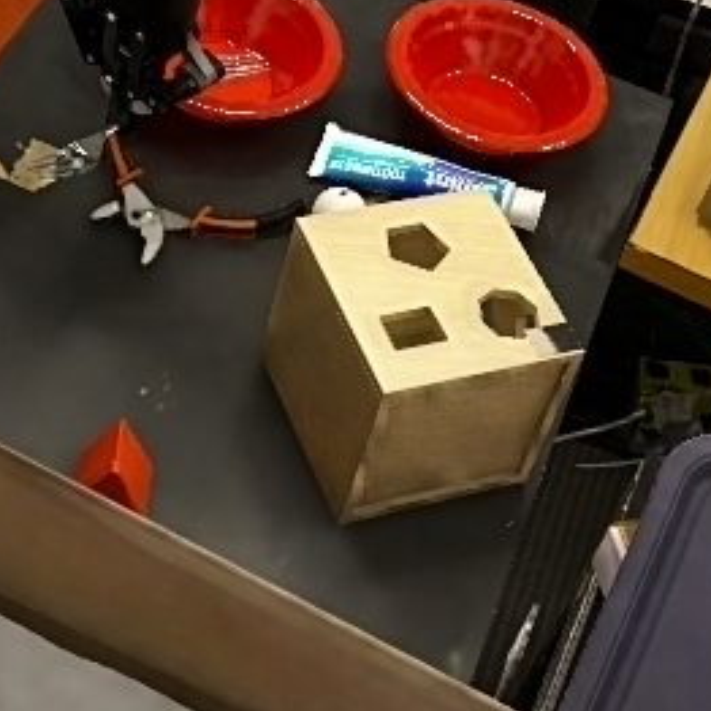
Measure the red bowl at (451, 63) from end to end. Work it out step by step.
True size ~ 17.8 cm
Edge pixels: (393, 25), (596, 126)
Apparent size = sqrt((596 - 393)**2 + (126 - 25)**2) = 227 px
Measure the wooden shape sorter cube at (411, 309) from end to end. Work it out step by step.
True size ~ 19.8 cm
Edge pixels: (386, 203), (455, 496)
Apparent size = sqrt((455 - 386)**2 + (496 - 203)**2) = 301 px
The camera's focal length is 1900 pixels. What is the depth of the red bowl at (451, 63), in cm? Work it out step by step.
Depth = focal length * true size / apparent size = 1900 * 17.8 / 227 = 149.0 cm
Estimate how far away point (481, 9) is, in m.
1.533
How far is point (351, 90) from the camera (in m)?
1.503
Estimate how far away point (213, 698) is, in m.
0.819
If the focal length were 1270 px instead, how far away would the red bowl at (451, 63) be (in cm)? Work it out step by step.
Depth = focal length * true size / apparent size = 1270 * 17.8 / 227 = 99.6 cm
